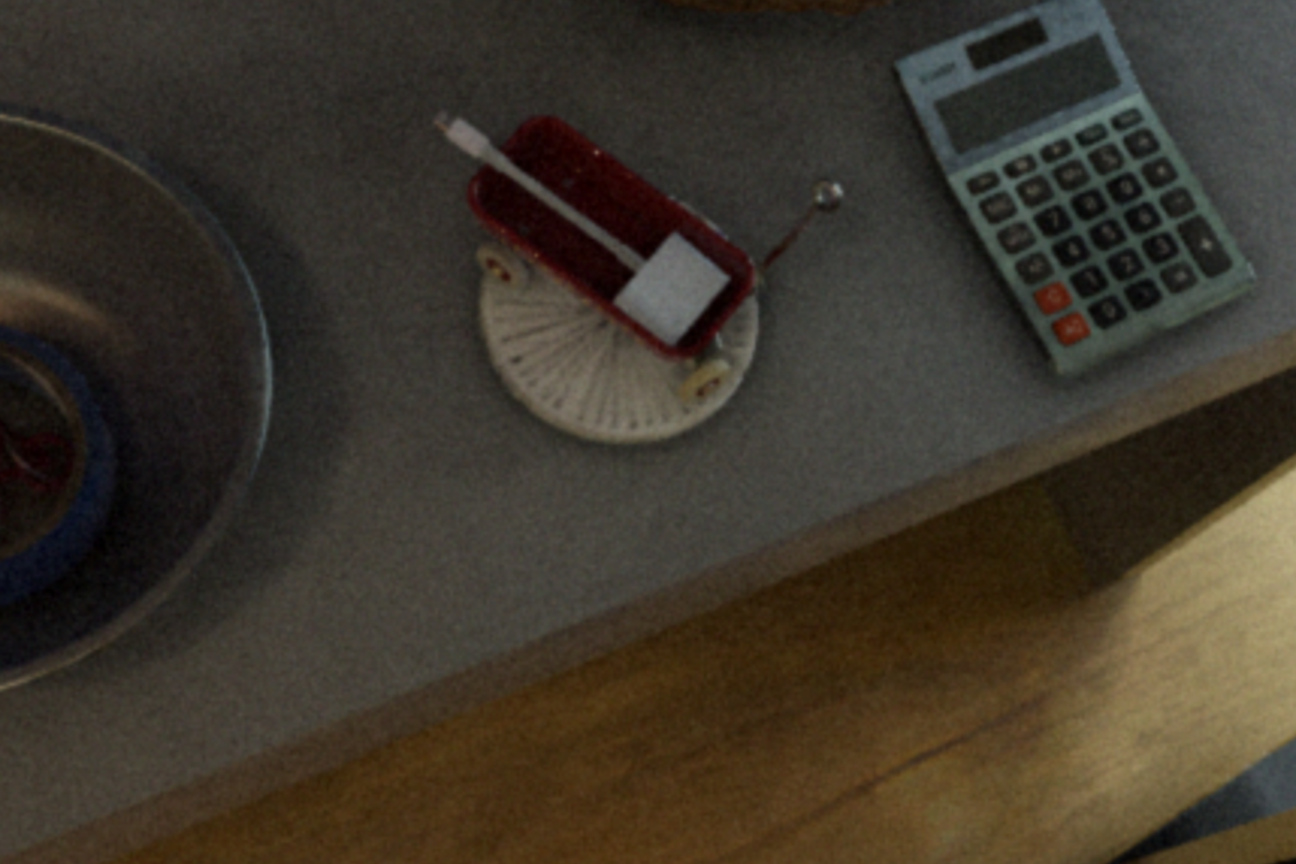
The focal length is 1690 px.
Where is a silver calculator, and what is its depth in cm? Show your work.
Location: (1046, 161)
Edge pixels: (980, 24), (1154, 335)
Size in pixels = √((1154 − 980)² + (335 − 24)²) = 356 px
Actual size ≈ 14.2 cm
Depth = focal length × actual size / size in pixels = 1690 × 14.2 / 356 = 67.4 cm
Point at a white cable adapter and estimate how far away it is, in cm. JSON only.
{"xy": [663, 288], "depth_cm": 59.2}
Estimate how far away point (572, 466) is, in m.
0.612
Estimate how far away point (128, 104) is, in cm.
63.0
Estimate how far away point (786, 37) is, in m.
0.690
